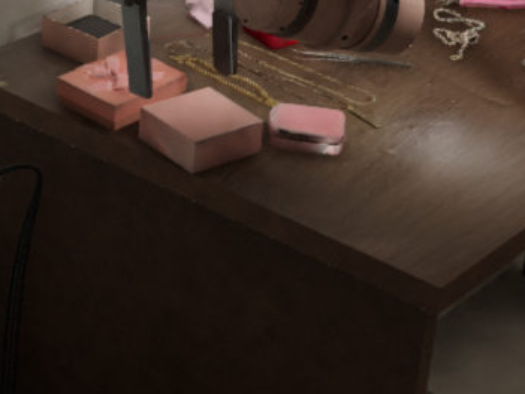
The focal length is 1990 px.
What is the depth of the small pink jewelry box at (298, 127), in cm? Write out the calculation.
True span ≈ 6.3 cm
Edge pixels: (269, 124), (345, 134)
Span in the image = √((345 - 269)² + (134 - 124)²) = 77 px
Depth = focal length · true span / span in the image = 1990 · 6.3 / 77 = 162.8 cm
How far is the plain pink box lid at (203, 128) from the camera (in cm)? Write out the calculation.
True span ≈ 9.0 cm
Edge pixels: (150, 145), (253, 114)
Span in the image = √((253 - 150)² + (145 - 114)²) = 108 px
Depth = focal length · true span / span in the image = 1990 · 9.0 / 108 = 165.8 cm
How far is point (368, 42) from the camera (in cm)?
148.7
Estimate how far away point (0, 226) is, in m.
1.856
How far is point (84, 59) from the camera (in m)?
1.787
